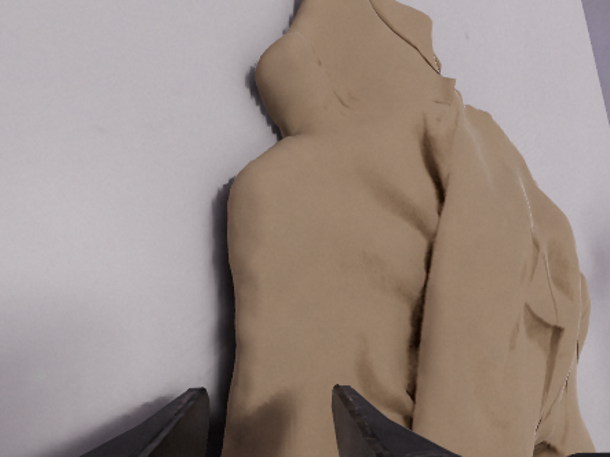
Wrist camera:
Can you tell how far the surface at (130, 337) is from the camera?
13.8 cm
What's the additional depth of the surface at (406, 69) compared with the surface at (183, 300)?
10.2 cm
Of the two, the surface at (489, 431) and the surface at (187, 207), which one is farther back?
The surface at (489, 431)
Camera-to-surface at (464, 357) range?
20.1 cm
